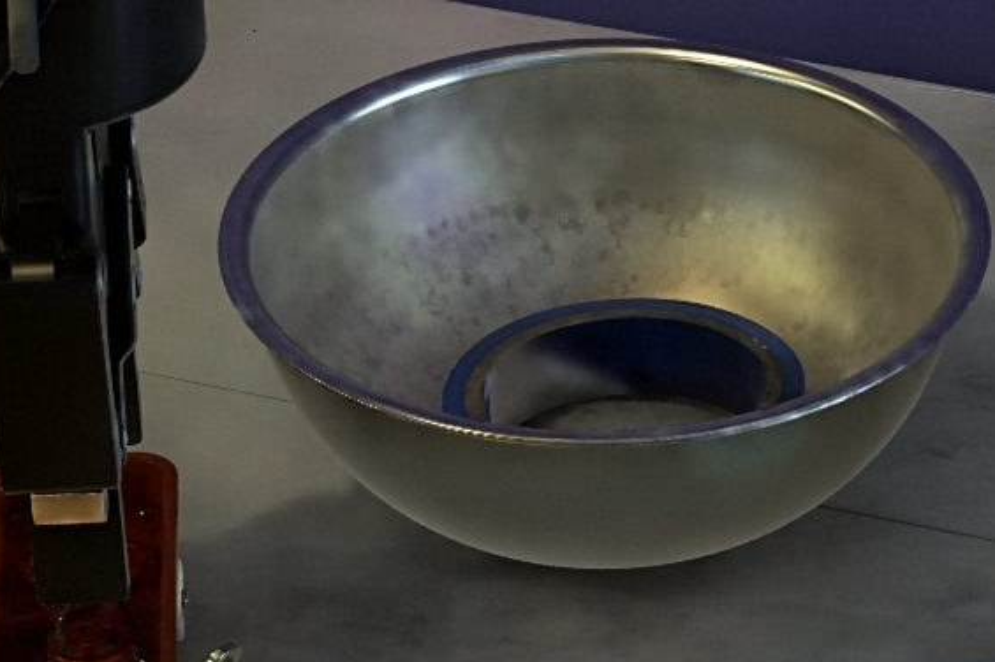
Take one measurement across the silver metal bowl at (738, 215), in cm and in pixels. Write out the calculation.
True size ≈ 18.4 cm
Edges: (232, 302), (969, 302)
Size in pixels = 969 − 232 = 737 px
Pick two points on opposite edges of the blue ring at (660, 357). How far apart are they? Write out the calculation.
True size ≈ 9.0 cm
Edges: (452, 367), (793, 351)
Size in pixels = √((793 − 452)² + (367 − 351)²) = 341 px
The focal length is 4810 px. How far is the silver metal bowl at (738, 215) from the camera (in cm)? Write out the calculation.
Distance = focal length × true size ÷ size in pixels = 4810 × 18.4 ÷ 737 = 120.1 cm
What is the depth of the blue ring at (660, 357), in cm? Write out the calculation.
Distance = focal length × true size ÷ size in pixels = 4810 × 9.0 ÷ 341 = 127.0 cm
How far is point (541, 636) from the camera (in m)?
1.217
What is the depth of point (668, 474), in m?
1.168
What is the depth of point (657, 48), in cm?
130.8
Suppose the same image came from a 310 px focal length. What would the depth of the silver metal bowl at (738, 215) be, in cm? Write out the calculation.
Distance = focal length × true size ÷ size in pixels = 310 × 18.4 ÷ 737 = 7.7 cm
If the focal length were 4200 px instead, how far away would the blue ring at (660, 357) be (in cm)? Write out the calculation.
Distance = focal length × true size ÷ size in pixels = 4200 × 9.0 ÷ 341 = 110.9 cm
